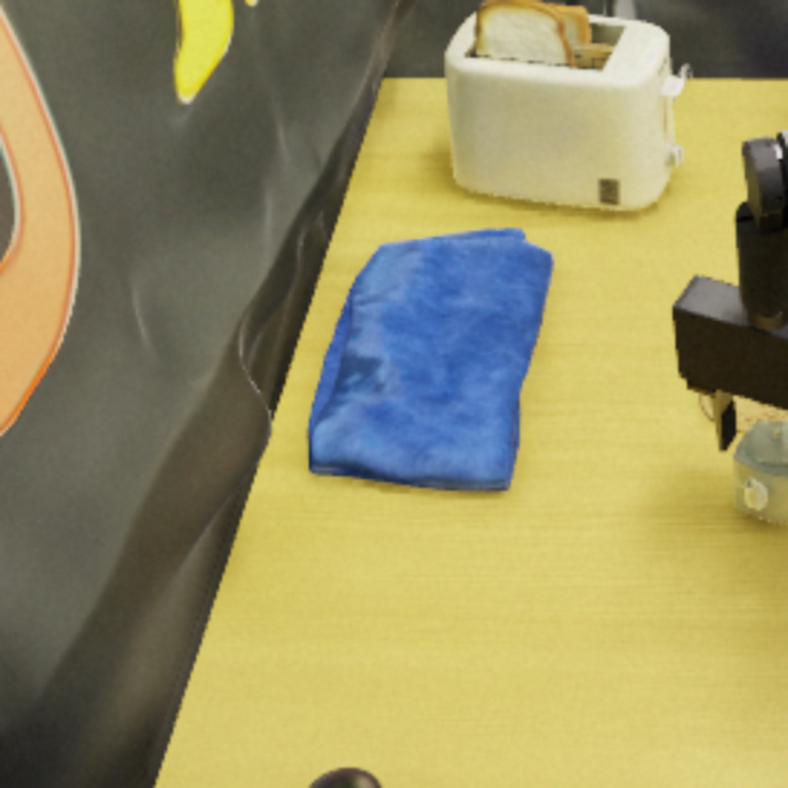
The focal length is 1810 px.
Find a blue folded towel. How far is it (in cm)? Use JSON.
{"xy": [402, 324], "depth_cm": 175.9}
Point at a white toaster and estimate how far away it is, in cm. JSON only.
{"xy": [627, 128], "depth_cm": 186.3}
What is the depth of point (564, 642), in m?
1.494
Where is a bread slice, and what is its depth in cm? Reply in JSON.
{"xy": [546, 33], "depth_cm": 186.5}
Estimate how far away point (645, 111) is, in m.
1.859
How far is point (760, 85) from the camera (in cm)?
212.7
